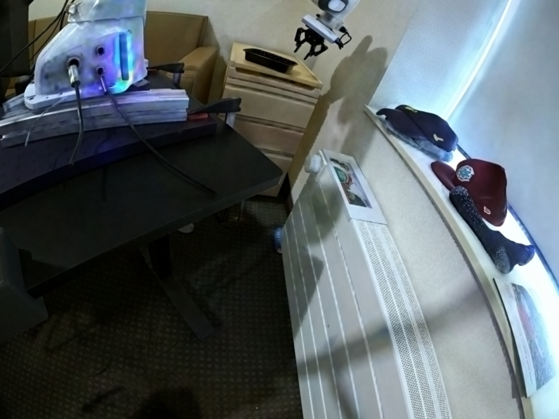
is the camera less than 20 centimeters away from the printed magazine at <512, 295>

no

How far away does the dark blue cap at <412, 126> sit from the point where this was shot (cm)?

58.2

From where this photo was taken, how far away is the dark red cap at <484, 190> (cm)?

49.1

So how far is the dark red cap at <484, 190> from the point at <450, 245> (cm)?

25.0

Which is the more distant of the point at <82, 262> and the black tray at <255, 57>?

black tray at <255, 57>

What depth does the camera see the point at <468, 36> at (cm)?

53.2

